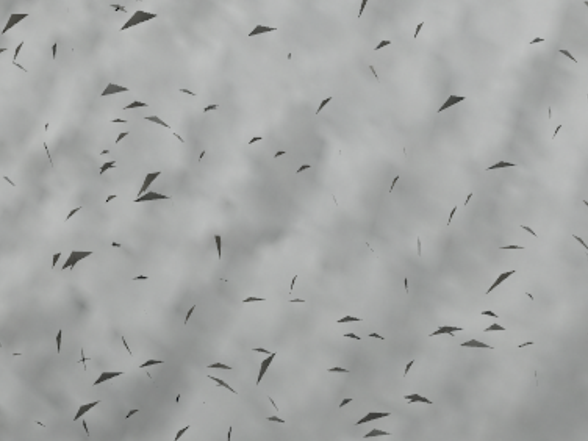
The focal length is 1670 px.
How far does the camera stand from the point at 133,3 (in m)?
0.093

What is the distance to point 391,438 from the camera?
7.9cm

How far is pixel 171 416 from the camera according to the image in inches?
3.21

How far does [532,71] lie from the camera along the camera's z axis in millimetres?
87

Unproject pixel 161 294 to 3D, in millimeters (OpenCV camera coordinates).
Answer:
(-7, 4, 84)

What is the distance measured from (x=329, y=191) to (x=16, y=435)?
0.064ft

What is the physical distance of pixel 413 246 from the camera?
0.274 feet

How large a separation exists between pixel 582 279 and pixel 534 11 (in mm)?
16

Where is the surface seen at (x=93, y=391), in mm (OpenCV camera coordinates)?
(-10, 8, 83)

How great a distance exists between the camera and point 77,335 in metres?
0.084

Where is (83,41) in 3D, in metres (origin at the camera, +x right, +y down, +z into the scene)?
(-0.011, -0.010, 0.092)

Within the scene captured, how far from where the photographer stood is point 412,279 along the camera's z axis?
0.272ft

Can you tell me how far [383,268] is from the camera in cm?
8.3

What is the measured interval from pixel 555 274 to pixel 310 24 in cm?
1.9

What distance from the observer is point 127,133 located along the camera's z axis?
89 millimetres
